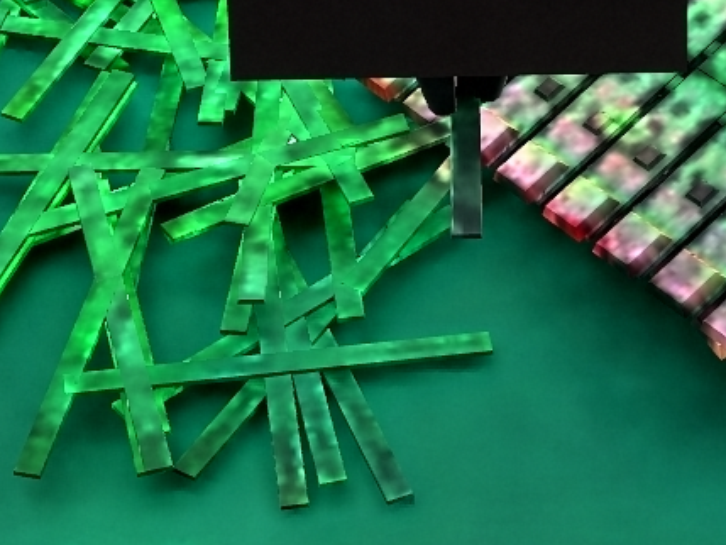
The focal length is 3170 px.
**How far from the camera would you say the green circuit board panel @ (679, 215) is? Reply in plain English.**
Looks like 458mm.

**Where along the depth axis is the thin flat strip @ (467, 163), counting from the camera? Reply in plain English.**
That's 417mm.

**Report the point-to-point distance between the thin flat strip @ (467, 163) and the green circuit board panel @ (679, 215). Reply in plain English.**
Somewhere around 52mm.

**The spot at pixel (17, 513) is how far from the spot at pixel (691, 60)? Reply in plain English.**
About 122mm.

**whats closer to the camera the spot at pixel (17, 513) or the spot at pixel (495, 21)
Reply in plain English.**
That would be the spot at pixel (495, 21).

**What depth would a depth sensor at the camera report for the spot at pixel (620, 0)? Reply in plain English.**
Roughly 289mm from the viewpoint.

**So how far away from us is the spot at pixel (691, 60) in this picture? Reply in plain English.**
Estimated at 476mm.

